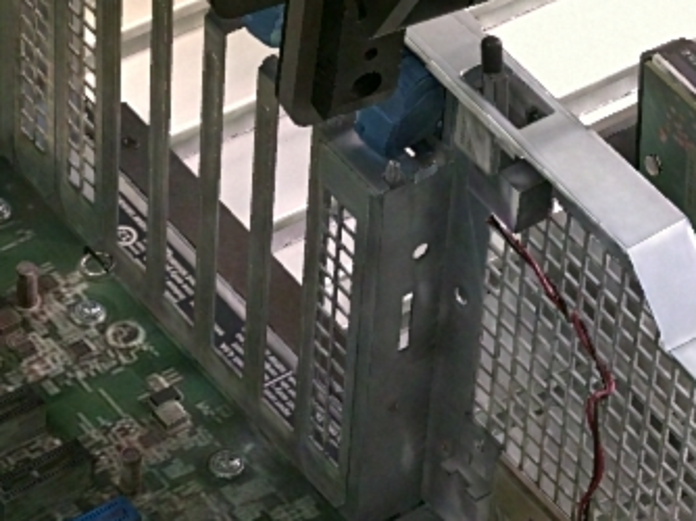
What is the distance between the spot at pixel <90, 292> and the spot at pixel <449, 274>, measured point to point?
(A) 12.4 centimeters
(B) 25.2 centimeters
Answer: (A) 12.4 centimeters
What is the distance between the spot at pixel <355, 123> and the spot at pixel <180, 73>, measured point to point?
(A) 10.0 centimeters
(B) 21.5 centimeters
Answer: (B) 21.5 centimeters
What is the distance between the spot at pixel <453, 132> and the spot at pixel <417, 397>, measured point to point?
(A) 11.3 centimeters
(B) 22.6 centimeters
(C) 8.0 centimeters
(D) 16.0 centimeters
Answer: (C) 8.0 centimeters
